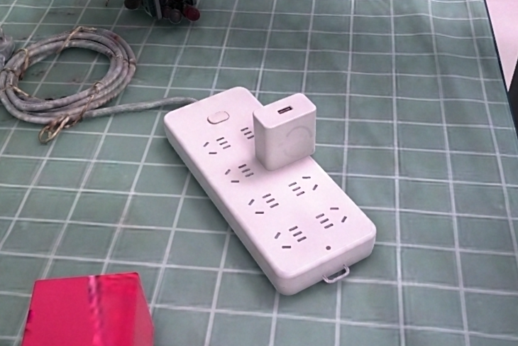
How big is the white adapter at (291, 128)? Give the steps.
Actual span ~ 5.6 cm
Edge pixels: (254, 143), (315, 120)
Apparent span = sqrt((315 - 254)**2 + (143 - 120)**2) = 65 px
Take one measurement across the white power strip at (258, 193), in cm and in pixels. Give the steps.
Actual span ~ 9.5 cm
Edge pixels: (225, 218), (310, 156)
Apparent span = sqrt((310 - 225)**2 + (218 - 156)**2) = 105 px
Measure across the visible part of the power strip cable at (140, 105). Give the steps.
Actual span ~ 11.4 cm
Edge pixels: (83, 114), (192, 98)
Apparent span = sqrt((192 - 83)**2 + (114 - 98)**2) = 110 px
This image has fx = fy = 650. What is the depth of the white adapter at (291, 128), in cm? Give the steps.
Depth = focal length * actual span / apparent span = 650 * 5.6 / 65 = 56.0 cm
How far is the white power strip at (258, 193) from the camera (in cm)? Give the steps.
Depth = focal length * actual span / apparent span = 650 * 9.5 / 105 = 58.8 cm
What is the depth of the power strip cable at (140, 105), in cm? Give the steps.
Depth = focal length * actual span / apparent span = 650 * 11.4 / 110 = 67.4 cm
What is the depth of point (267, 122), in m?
0.539
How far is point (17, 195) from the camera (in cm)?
60.6
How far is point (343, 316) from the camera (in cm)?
50.0
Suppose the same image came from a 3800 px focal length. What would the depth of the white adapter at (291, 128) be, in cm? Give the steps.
Depth = focal length * actual span / apparent span = 3800 * 5.6 / 65 = 327.4 cm
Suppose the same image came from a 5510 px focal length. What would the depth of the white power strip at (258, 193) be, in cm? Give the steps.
Depth = focal length * actual span / apparent span = 5510 * 9.5 / 105 = 498.5 cm
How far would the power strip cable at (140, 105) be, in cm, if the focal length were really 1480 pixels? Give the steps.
Depth = focal length * actual span / apparent span = 1480 * 11.4 / 110 = 153.4 cm
